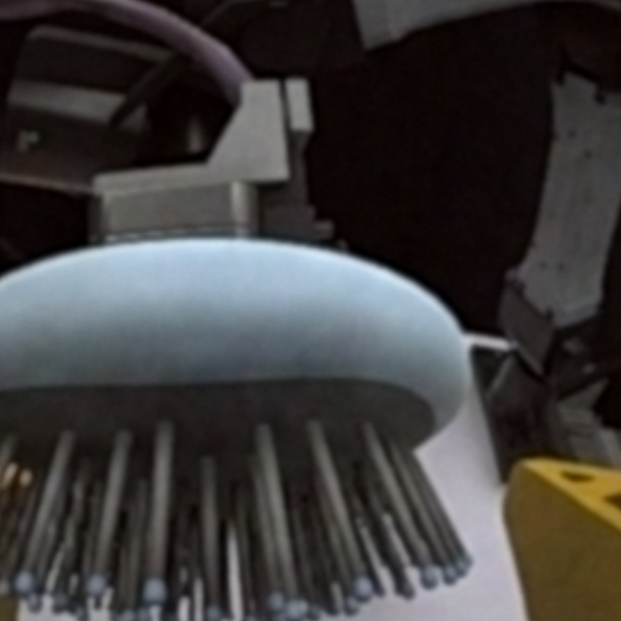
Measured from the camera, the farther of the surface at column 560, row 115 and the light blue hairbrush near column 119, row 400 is the surface at column 560, row 115.
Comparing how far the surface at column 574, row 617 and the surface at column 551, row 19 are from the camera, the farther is the surface at column 551, row 19.
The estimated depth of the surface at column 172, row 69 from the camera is 18.3 cm.
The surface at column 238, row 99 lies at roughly 14.2 cm from the camera.
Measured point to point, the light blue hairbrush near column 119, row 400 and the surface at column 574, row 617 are 7.9 cm apart.
